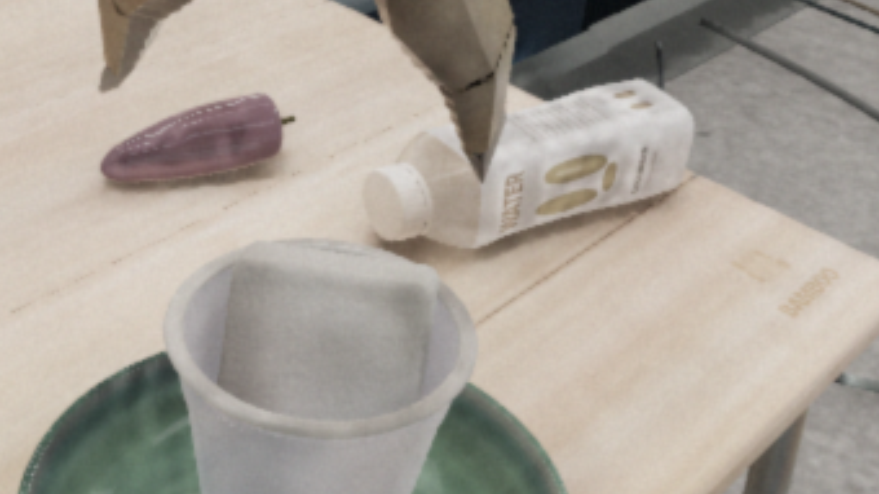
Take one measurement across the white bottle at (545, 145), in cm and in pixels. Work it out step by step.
Physical span ≈ 6.4 cm
Edge pixels: (534, 106), (566, 216)
Apparent span = sqrt((566 - 534)^2 + (216 - 106)^2) = 115 px
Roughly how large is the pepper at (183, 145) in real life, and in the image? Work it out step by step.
Physical span ≈ 11.6 cm
Edge pixels: (100, 166), (294, 118)
Apparent span = sqrt((294 - 100)^2 + (166 - 118)^2) = 200 px
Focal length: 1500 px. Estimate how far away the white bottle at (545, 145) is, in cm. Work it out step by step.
Depth = focal length * physical span / apparent span = 1500 * 6.4 / 115 = 83.5 cm
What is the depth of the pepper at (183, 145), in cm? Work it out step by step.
Depth = focal length * physical span / apparent span = 1500 * 11.6 / 200 = 87.0 cm
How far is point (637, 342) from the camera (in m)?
0.754
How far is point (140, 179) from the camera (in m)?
0.817
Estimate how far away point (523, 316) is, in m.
0.761
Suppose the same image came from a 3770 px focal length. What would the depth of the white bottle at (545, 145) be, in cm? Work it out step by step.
Depth = focal length * physical span / apparent span = 3770 * 6.4 / 115 = 209.8 cm
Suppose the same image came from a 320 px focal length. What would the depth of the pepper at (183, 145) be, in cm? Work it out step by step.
Depth = focal length * physical span / apparent span = 320 * 11.6 / 200 = 18.6 cm
